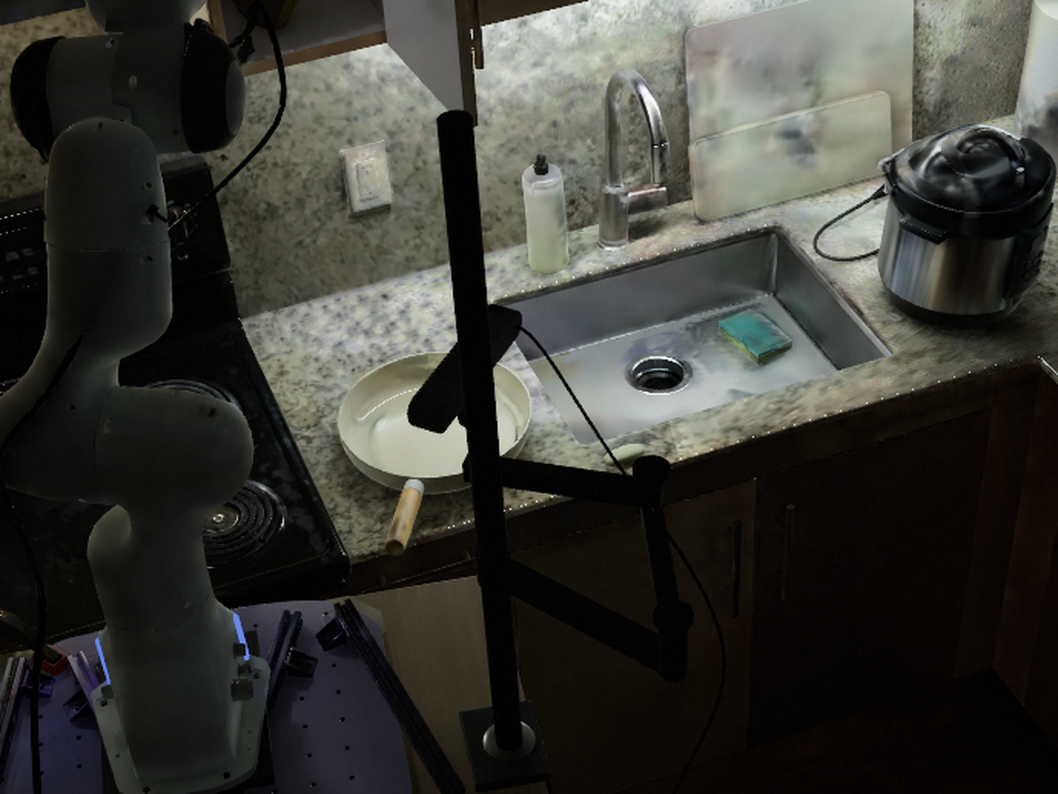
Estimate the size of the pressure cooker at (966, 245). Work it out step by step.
True span ≈ 30.8 cm
Edge pixels: (966, 124), (966, 328)
Span in the image = 328 − 124 = 204 px
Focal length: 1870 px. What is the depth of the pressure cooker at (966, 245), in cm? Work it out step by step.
Depth = focal length × true span ÷ span in the image = 1870 × 30.8 ÷ 204 = 282.3 cm
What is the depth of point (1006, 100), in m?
3.324
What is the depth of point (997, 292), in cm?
283.5
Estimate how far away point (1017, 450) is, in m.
2.998
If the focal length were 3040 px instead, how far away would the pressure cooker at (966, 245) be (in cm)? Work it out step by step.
Depth = focal length × true span ÷ span in the image = 3040 × 30.8 ÷ 204 = 459.0 cm
